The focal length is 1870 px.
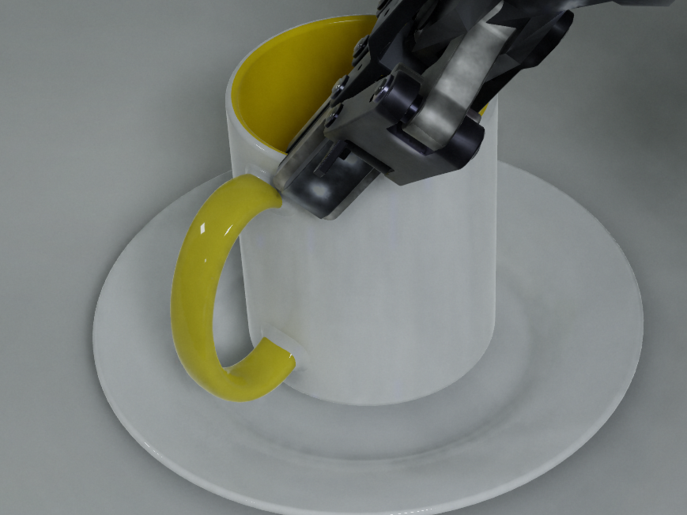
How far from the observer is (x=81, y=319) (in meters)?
0.672

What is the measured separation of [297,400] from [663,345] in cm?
12.9

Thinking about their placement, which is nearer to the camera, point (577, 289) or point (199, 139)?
point (577, 289)

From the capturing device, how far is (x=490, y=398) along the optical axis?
0.625m

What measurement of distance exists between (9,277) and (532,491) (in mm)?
216

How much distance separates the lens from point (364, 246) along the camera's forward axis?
0.548m

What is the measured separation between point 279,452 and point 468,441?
0.200 feet

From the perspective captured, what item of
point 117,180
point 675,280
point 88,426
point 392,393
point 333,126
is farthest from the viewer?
point 117,180

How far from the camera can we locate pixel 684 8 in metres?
0.803

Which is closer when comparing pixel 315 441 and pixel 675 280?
pixel 315 441

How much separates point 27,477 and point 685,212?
26.4cm

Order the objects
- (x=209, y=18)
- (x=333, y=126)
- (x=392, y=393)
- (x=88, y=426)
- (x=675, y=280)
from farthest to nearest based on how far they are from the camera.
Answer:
1. (x=209, y=18)
2. (x=675, y=280)
3. (x=88, y=426)
4. (x=392, y=393)
5. (x=333, y=126)

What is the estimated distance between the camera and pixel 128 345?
63.4cm

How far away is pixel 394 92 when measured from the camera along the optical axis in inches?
17.04

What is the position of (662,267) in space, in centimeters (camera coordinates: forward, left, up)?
(67.8, -11.6, -0.4)

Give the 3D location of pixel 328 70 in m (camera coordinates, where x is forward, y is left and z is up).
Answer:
(0.600, 0.005, 0.060)

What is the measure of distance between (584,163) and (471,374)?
12.9 cm

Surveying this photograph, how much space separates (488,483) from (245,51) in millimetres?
282

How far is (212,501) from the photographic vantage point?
0.603 metres

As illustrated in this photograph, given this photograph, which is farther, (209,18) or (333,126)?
(209,18)

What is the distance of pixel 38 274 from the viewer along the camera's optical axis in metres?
0.691

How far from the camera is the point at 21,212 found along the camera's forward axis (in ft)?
2.359

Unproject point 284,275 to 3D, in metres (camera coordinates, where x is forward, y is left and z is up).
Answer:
(0.566, 0.018, -0.005)
